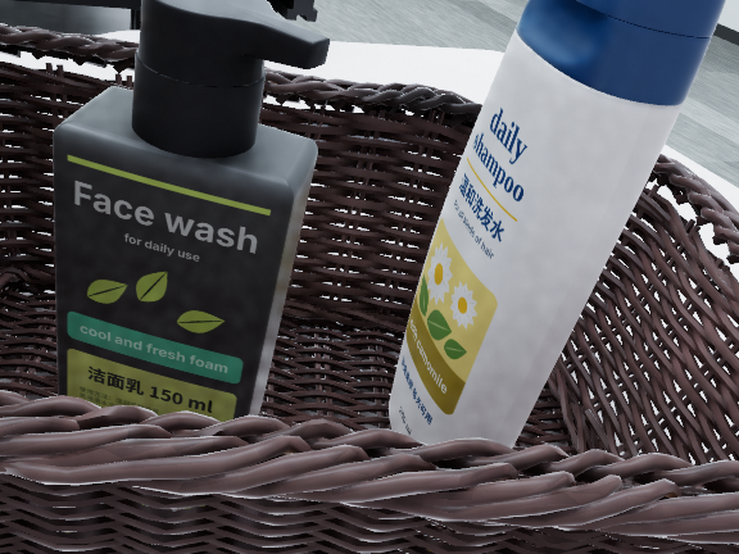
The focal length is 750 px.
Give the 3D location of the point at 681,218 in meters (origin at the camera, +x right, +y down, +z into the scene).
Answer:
(0.118, -0.022, 0.288)

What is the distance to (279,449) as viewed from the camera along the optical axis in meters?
0.128

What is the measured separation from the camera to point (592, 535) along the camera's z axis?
160 mm

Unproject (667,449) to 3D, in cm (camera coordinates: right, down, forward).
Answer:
(9.9, 5.7, 25.2)

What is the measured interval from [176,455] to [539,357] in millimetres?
118

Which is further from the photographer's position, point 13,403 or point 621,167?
point 621,167

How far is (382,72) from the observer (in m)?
0.648

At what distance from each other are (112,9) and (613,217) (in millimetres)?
884

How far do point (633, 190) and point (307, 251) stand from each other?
151 millimetres

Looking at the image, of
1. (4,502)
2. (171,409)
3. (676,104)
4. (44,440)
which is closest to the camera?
(44,440)

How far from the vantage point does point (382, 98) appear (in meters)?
0.279

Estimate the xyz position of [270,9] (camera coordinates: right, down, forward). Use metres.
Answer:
(-0.023, -0.063, 0.174)

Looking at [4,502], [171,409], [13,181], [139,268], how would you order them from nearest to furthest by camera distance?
[4,502] < [139,268] < [171,409] < [13,181]

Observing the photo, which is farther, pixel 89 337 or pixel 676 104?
pixel 89 337

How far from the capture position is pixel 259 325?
0.201 m

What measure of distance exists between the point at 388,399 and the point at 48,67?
17.4 centimetres

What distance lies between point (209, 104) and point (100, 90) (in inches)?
4.63

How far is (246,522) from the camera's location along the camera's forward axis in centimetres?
15.8

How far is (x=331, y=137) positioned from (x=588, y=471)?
17.7cm

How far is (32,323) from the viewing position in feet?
0.885

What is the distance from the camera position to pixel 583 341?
0.998 feet

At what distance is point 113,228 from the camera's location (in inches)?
7.46

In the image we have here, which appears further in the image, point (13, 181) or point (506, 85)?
point (13, 181)
